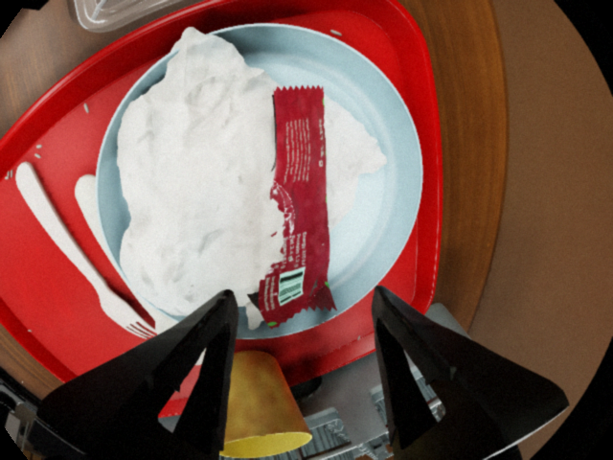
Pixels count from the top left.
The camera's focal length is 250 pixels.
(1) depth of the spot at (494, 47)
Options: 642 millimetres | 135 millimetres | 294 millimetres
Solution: 135 millimetres
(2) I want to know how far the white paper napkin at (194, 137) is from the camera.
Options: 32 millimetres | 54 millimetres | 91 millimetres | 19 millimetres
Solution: 91 millimetres
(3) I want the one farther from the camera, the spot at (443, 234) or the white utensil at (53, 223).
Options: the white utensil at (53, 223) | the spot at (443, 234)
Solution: the spot at (443, 234)
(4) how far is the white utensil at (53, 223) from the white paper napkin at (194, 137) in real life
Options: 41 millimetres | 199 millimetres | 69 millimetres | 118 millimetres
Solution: 118 millimetres
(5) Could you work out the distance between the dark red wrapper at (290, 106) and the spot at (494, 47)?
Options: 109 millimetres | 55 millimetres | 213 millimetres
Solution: 213 millimetres
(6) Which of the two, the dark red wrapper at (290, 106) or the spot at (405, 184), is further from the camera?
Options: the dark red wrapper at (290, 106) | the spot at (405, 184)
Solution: the spot at (405, 184)
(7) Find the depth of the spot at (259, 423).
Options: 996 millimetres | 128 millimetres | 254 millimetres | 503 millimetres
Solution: 128 millimetres
